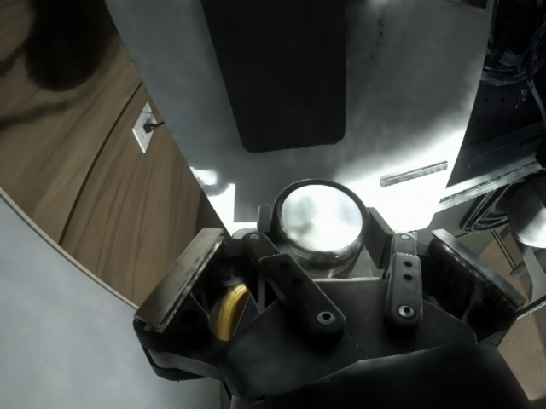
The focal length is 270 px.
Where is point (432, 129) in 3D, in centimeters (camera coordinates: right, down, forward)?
(10.8, -5.1, 15.8)

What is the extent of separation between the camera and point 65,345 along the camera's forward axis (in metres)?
0.29

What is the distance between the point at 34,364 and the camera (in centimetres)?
21.8

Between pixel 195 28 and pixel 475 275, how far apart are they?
165 millimetres

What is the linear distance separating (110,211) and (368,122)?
52.5 centimetres

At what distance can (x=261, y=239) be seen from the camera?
118 mm

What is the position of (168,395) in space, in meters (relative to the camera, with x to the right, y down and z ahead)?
(-0.269, 0.494, 0.550)

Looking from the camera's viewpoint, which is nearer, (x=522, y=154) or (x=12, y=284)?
(x=522, y=154)

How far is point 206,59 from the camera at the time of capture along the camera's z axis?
0.400 feet

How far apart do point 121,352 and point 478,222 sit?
70.2 cm

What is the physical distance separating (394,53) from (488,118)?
0.577ft

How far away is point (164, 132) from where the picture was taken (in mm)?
839

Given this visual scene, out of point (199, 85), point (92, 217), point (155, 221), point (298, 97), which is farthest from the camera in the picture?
point (155, 221)

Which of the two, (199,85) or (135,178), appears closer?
(199,85)

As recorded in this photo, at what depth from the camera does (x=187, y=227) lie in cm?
97.1

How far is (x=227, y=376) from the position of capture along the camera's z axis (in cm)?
6.2

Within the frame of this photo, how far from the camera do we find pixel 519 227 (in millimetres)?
290

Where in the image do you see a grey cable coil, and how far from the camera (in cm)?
(520, 65), 13.1 cm
